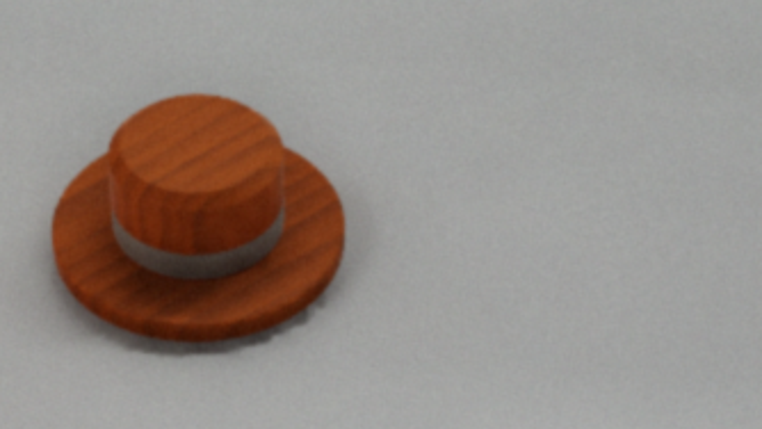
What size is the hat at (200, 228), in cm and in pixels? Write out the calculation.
Physical span ≈ 3.0 cm
Edge pixels: (108, 321), (283, 146)
Apparent span = √((283 − 108)² + (321 − 146)²) = 247 px
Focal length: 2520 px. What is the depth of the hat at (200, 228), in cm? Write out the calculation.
Depth = focal length × physical span ÷ apparent span = 2520 × 3.0 ÷ 247 = 30.6 cm
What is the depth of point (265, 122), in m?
0.305
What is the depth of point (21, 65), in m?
0.337
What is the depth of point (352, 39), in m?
0.342
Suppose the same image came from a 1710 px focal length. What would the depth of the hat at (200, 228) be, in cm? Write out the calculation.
Depth = focal length × physical span ÷ apparent span = 1710 × 3.0 ÷ 247 = 20.8 cm
